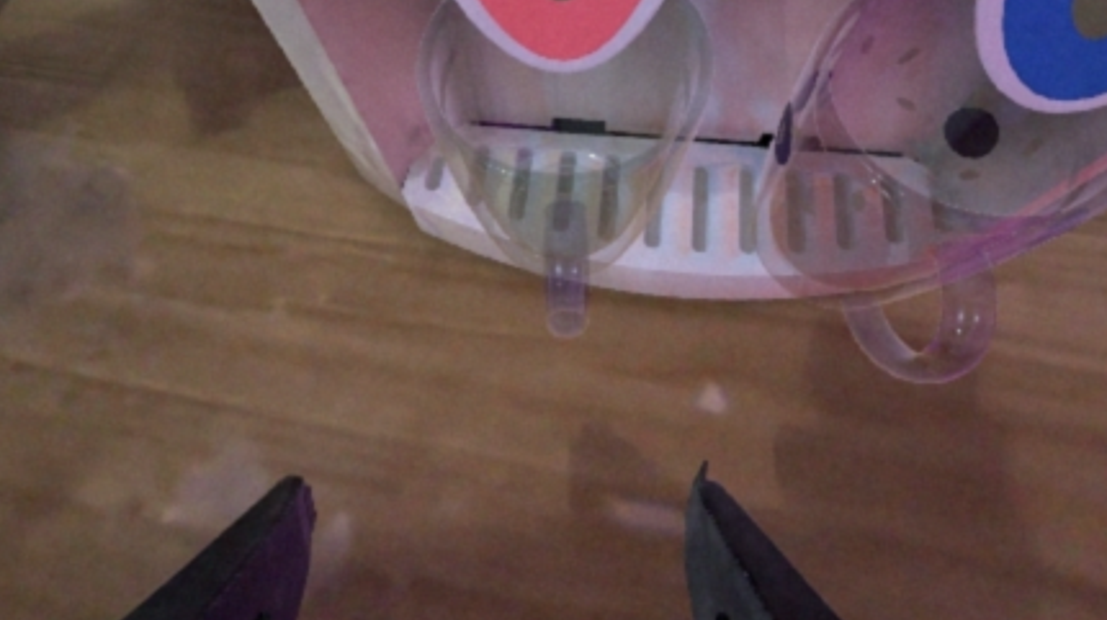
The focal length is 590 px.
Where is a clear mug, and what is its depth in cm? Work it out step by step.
Pixel: (863, 214)
Edge pixels: (808, 59), (1034, 246)
Span in pixels = √((1034 - 808)² + (246 - 59)²) = 293 px
Physical span ≈ 6.4 cm
Distance = focal length · physical span / span in pixels = 590 · 6.4 / 293 = 12.9 cm
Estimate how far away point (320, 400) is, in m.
0.222
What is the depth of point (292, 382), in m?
0.226
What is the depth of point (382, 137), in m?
0.206
